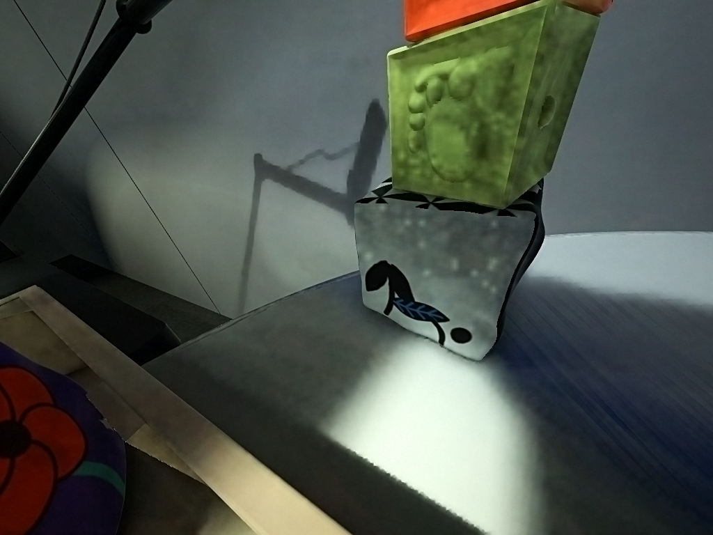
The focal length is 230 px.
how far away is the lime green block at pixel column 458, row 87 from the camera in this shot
7.9 centimetres

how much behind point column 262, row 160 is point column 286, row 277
32.7 centimetres

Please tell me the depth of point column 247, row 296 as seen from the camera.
137.0 centimetres

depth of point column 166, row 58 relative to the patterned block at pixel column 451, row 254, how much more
58.2 centimetres

